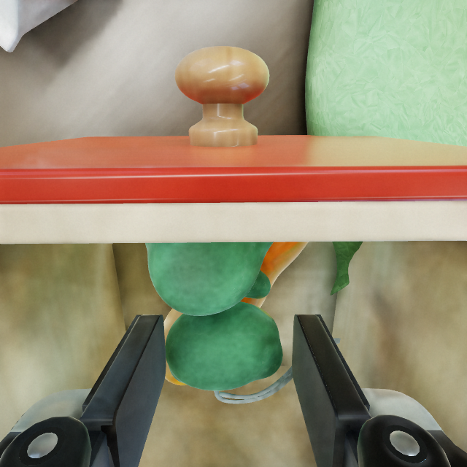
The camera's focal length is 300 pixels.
The spot at (407, 114) within 4 centimeters of the fingers' ends?
=> Nope
distance from camera to the spot at (287, 341) in cm?
=> 15.3 centimeters
As the gripper's camera sees it, which way, up or down, to aim at the spot at (122, 47)?
=> Up
How much should the claw move across and up or down to aim at the spot at (287, 341) in cm?
=> Right by 2.9 centimeters, down by 3.7 centimeters
How far should the hand move laterally to line up with the spot at (122, 47) in cm?
=> Left by 4.3 centimeters
